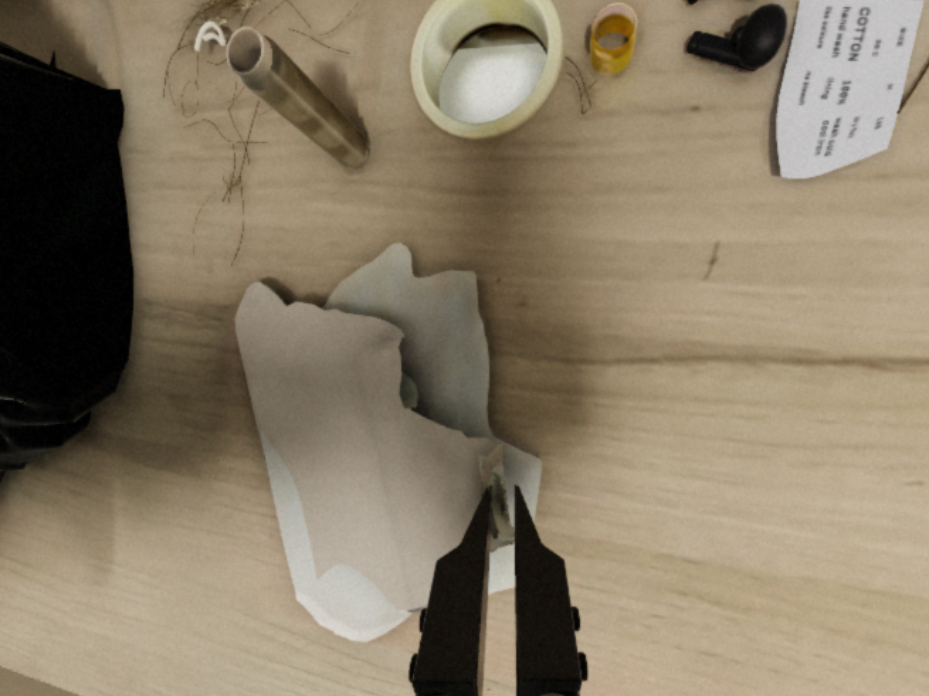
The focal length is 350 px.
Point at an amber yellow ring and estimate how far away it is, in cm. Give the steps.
Location: (616, 12)
Edge pixels: (590, 38), (635, 38)
Size in the image = 635 - 590 = 45 px
Real size ≈ 1.8 cm
Distance from the camera = focal length · real size / size in the image = 350 · 1.8 / 45 = 14.0 cm
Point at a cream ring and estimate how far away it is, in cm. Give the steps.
Location: (499, 0)
Edge pixels: (411, 57), (561, 57)
Size in the image = 561 - 411 = 150 px
Real size ≈ 7.2 cm
Distance from the camera = focal length · real size / size in the image = 350 · 7.2 / 150 = 16.8 cm
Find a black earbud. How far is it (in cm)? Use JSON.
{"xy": [763, 46], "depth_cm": 13.2}
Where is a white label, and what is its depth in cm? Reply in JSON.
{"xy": [831, 54], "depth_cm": 13.8}
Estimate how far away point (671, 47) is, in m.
0.15
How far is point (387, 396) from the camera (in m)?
0.16
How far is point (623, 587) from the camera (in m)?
0.17
